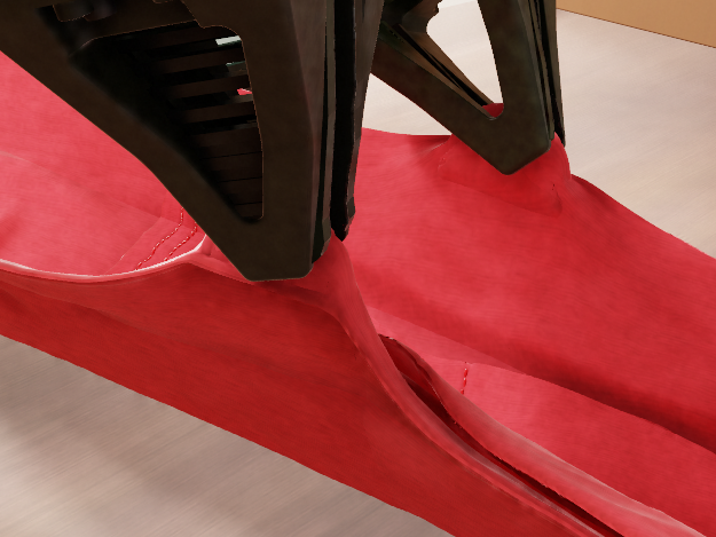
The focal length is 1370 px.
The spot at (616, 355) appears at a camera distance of 0.37 meters.
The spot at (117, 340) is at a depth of 0.36 meters.
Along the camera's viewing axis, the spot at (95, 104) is 0.26 meters out.
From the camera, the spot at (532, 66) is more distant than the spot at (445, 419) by 0.06 meters.
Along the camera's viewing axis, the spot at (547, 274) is 0.38 meters out.
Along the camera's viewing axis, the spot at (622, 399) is 0.37 meters out.
